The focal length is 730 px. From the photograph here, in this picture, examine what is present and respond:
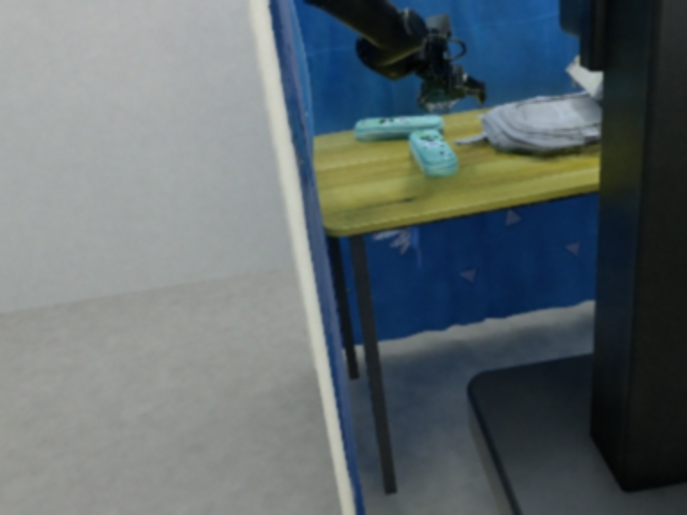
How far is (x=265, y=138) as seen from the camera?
8.679 feet

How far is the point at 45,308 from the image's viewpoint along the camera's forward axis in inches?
112.03

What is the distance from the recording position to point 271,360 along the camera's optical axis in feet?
7.626

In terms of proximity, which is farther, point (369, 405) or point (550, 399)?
point (369, 405)

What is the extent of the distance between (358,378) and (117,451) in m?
0.706

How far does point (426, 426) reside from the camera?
1.944 metres

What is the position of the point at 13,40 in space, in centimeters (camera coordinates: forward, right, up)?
(242.6, -107.9, 71.2)

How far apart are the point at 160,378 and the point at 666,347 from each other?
5.230 ft

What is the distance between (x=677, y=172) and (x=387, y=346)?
53.15 inches

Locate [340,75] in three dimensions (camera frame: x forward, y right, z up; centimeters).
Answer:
(184.2, -0.6, 46.1)

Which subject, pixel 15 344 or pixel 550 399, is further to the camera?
pixel 15 344

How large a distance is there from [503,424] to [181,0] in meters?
1.716

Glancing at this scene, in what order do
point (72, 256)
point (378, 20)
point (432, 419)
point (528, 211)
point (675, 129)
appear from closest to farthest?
point (675, 129)
point (378, 20)
point (432, 419)
point (528, 211)
point (72, 256)

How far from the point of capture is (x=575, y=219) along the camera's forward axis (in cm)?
214.5

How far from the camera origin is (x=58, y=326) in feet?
8.880

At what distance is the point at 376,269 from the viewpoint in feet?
6.985

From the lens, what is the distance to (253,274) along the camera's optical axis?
2871mm
